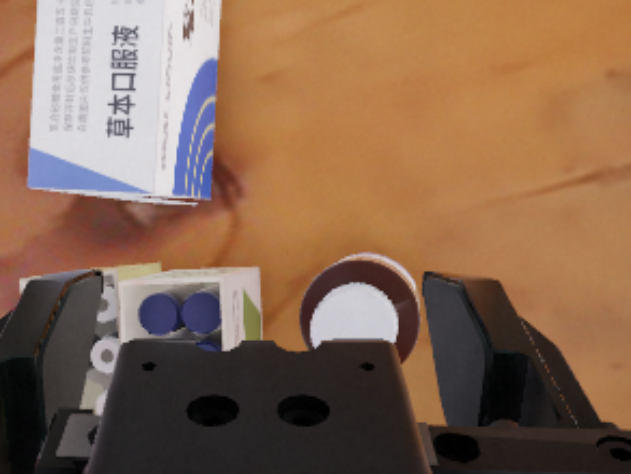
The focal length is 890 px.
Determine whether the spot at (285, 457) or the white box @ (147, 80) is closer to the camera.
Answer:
spot at (285, 457)
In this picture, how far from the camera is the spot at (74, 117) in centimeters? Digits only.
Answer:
31.0
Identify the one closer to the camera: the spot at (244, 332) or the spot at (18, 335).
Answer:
spot at (18, 335)
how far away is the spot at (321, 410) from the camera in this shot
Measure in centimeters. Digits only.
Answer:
10.2
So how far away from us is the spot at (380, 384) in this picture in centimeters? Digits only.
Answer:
10.5
